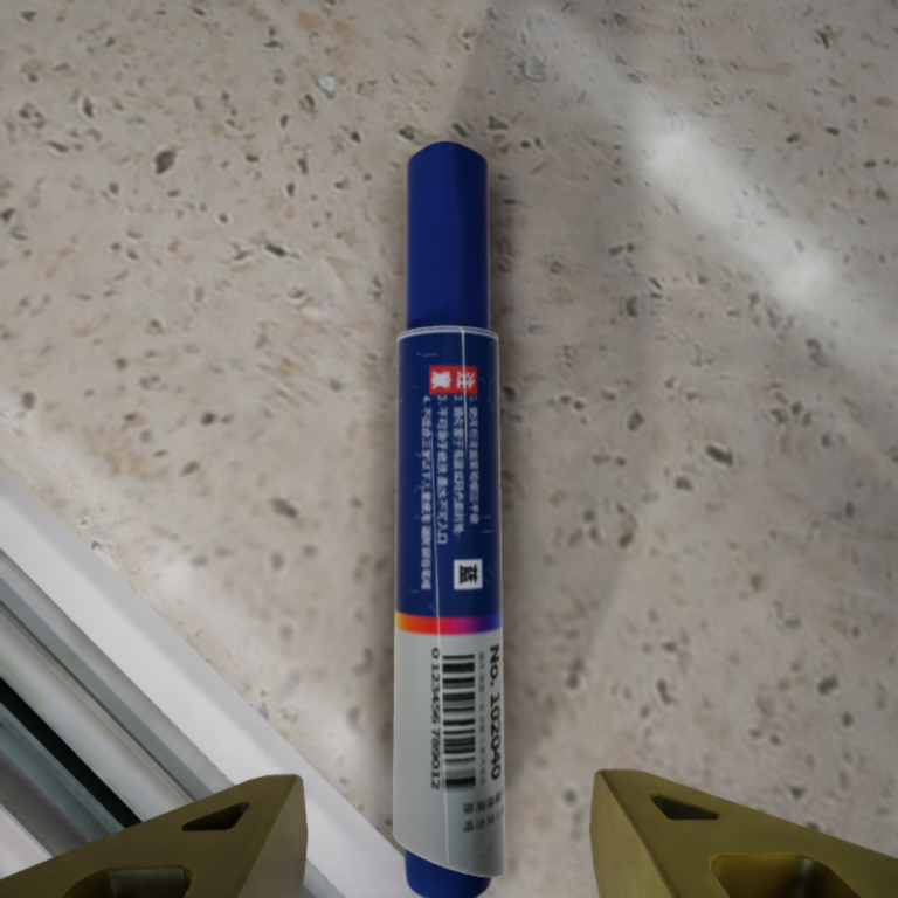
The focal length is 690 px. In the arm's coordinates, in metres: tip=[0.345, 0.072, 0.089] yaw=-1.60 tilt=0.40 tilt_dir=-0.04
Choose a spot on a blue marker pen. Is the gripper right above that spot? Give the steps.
Blue marker pen: pixel (465, 815)
Going straight down, the gripper lands at: (445, 743)
Offset right in the image ~ 0.002 m
Offset up in the image ~ -0.012 m
Image right, in the arm's axes = (cos(yaw), sin(yaw)) = (cos(-1.60), sin(-1.60)) = (-0.029, -1.000)
Image up, in the arm's axes = (-sin(yaw), cos(yaw)) = (1.000, -0.029)
Move = offset right * image right + offset up * image up = 0.002 * (-0.029, -1.000) + (-0.012) * (1.000, -0.029) = (-0.012, -0.002) m
Goal = tip + move = (0.345, 0.072) + (-0.012, -0.002) = (0.333, 0.070) m
Distance to move = sqrt((-0.012)**2 + (-0.002)**2) = 0.012 m
Lined up (within 0.02 m)? 0.012 < 0.02, so yes
